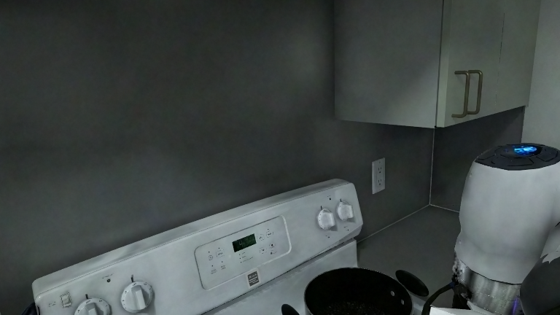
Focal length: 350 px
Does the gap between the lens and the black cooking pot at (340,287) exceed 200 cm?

No.

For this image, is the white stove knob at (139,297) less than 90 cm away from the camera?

Yes.

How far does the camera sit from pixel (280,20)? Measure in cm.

84.7

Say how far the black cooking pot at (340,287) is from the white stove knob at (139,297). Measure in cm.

47.3

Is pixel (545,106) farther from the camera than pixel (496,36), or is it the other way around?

pixel (545,106)

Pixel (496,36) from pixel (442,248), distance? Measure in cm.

64.8

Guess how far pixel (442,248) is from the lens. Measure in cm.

113.8

